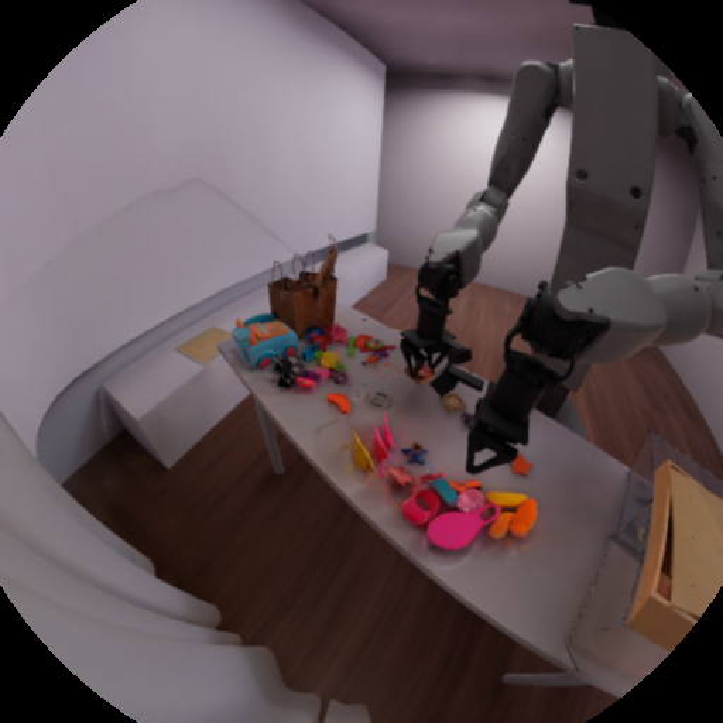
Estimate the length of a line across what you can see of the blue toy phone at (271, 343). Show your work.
Real size: about 17.3 cm
Edges: (234, 343), (299, 343)
Apparent size = 299 - 234 = 65 px
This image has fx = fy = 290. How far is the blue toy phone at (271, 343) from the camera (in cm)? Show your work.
Depth = focal length * real size / apparent size = 290 * 17.3 / 65 = 77.2 cm
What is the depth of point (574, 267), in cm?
52.1
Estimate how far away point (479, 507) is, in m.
0.416
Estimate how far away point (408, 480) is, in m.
0.446
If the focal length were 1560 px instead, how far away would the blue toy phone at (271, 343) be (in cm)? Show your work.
Depth = focal length * real size / apparent size = 1560 * 17.3 / 65 = 415.2 cm
